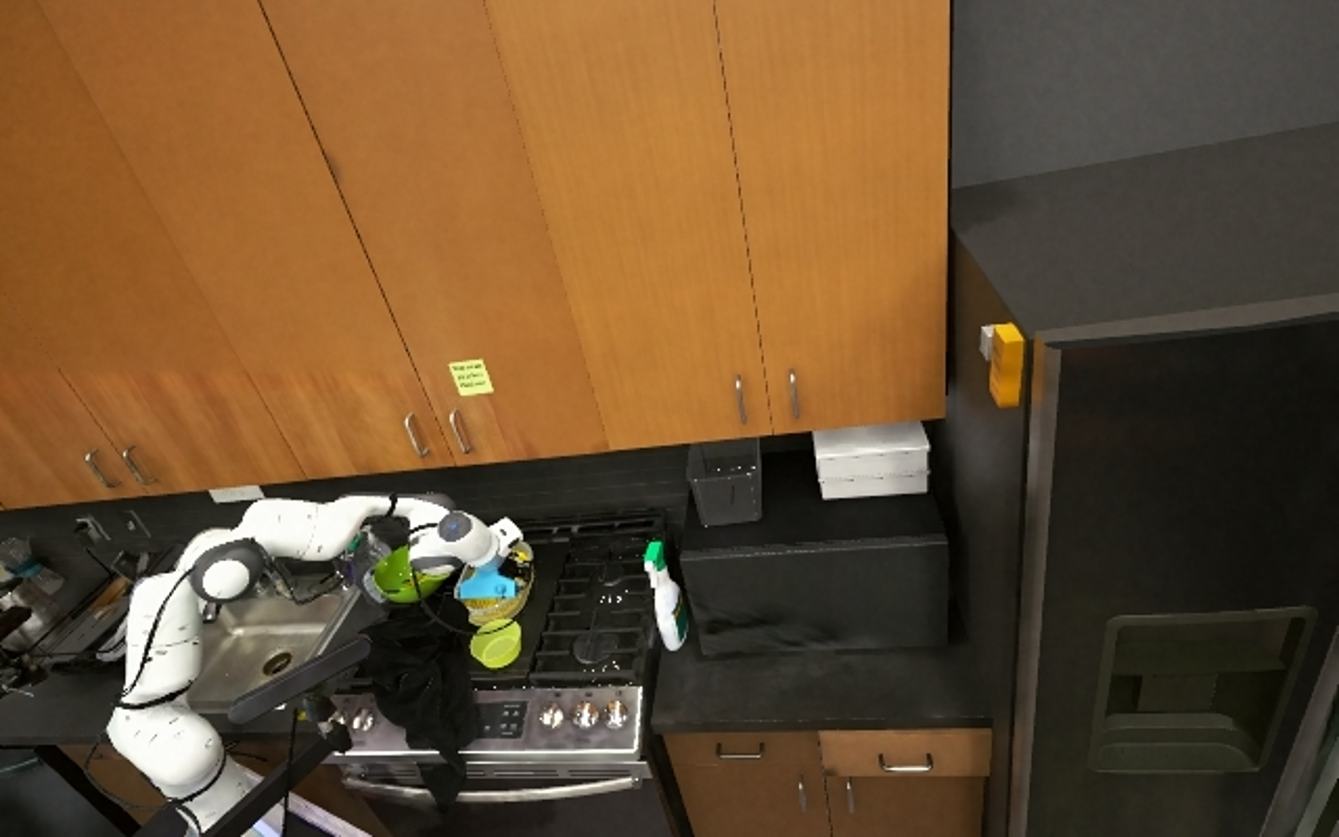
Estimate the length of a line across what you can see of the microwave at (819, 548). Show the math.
Actual span ≈ 54.2 cm
Opposite edges: (680, 554), (949, 544)
Apparent span = sqrt((949 - 680)^2 + (554 - 544)^2) = 269 px
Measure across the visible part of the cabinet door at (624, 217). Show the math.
Actual span ≈ 35.1 cm
Opposite edges: (548, 228), (740, 202)
Apparent span = sqrt((740 - 548)^2 + (228 - 202)^2) = 194 px
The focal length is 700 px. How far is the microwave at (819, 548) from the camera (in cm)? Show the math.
Distance = focal length * actual span / apparent span = 700 * 54.2 / 269 = 141.0 cm
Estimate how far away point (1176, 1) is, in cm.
124.6
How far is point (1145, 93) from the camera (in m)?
1.325
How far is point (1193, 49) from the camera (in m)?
1.281
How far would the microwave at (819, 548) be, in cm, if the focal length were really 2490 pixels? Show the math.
Distance = focal length * actual span / apparent span = 2490 * 54.2 / 269 = 501.7 cm
